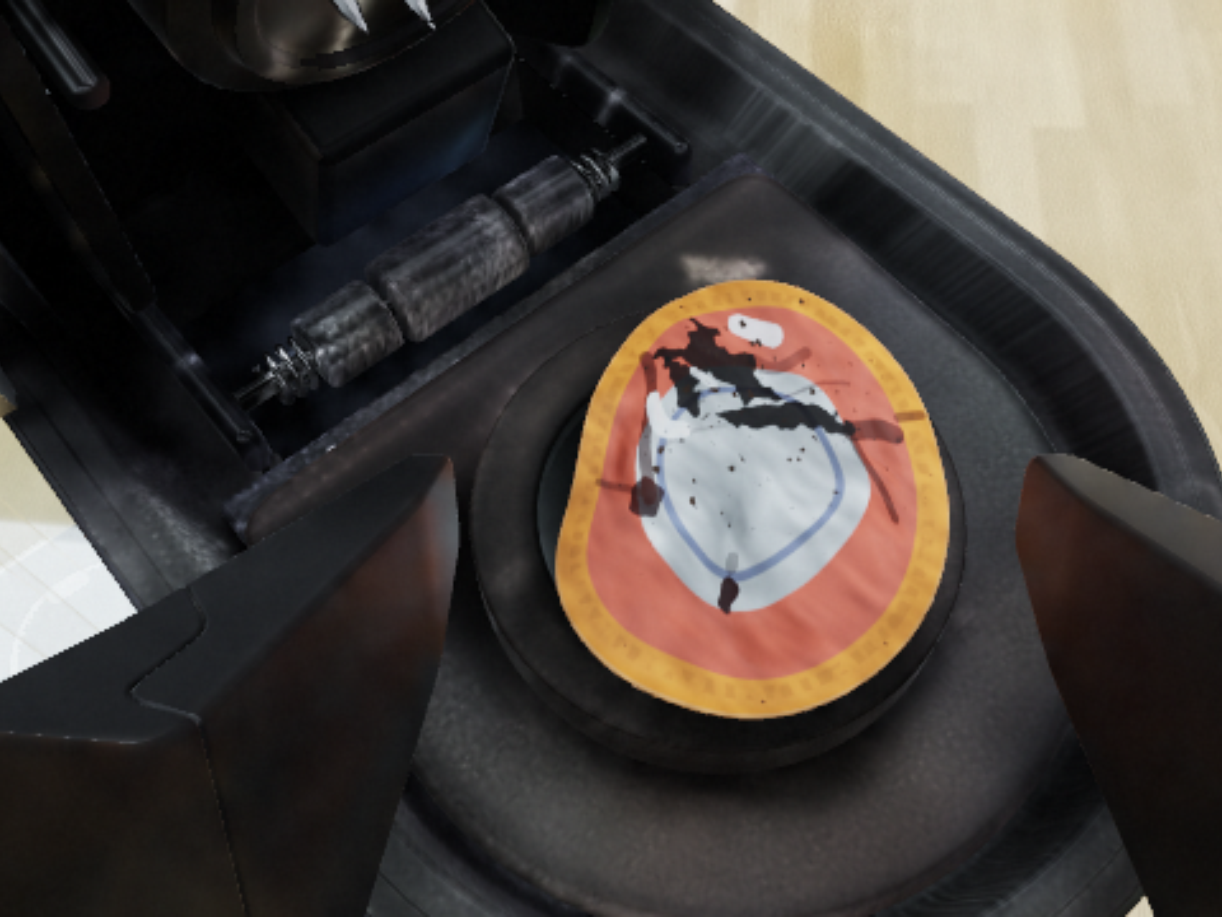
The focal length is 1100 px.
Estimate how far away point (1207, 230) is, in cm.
50.1
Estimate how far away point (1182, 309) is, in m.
0.48
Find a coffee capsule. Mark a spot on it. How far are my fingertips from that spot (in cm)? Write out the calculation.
Where the fingertips would meet: at (737, 504), depth ≈ 11.2 cm
Coffee capsule: at (823, 477), depth ≈ 12.5 cm
Ahead = object depth - fingertip depth = 12.5 - 11.2 = 1.3 cm
Right of the fingertips ≈ 1.1 cm
Down from the fingertips ≈ -0.3 cm
Straight-line distance = √(ahead² + right² + down²) = √(1.3² + 1.1² + (-0.3)²) = 1.7 cm
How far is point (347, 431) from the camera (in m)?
0.14
